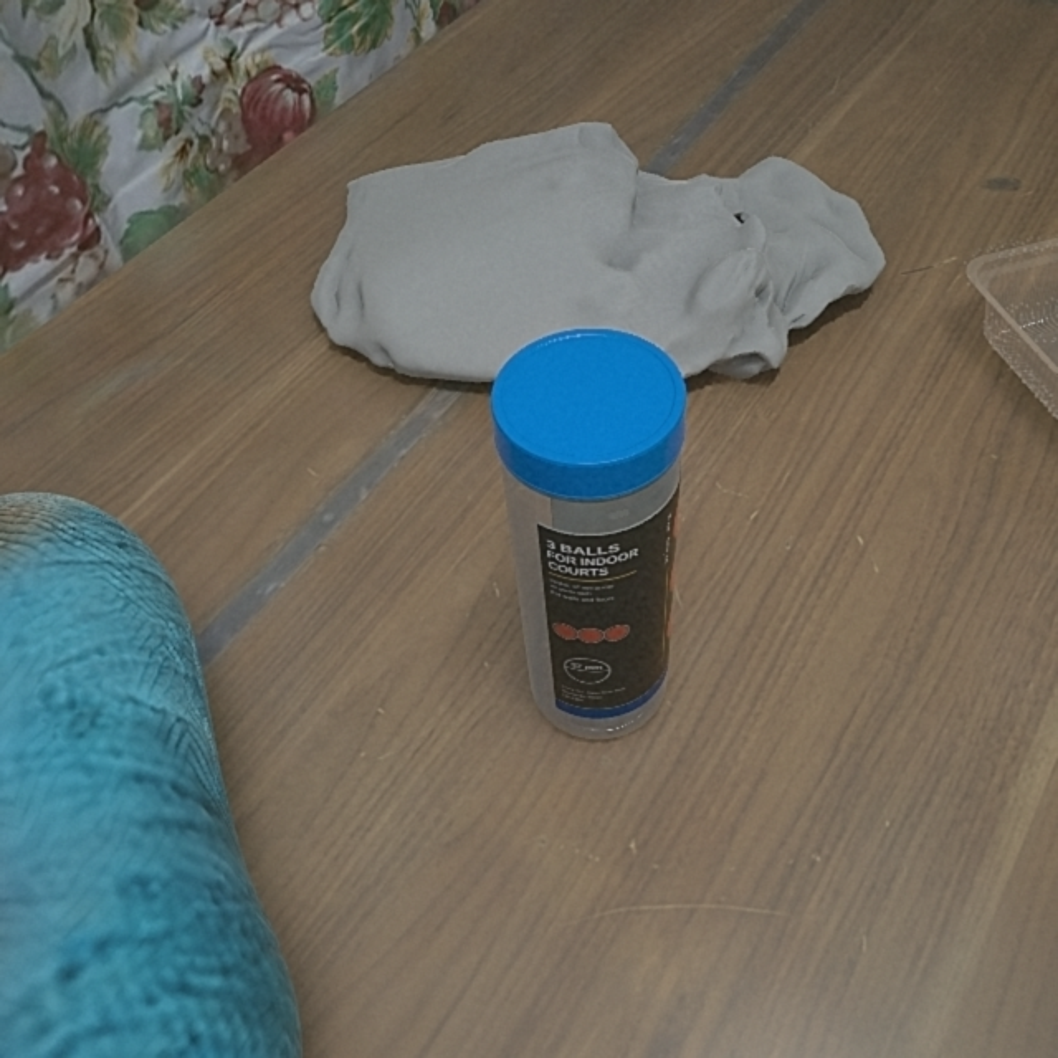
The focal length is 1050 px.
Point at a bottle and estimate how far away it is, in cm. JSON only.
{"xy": [592, 561], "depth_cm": 35.6}
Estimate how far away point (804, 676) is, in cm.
47.5
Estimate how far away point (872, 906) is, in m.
0.41
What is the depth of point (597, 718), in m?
0.44
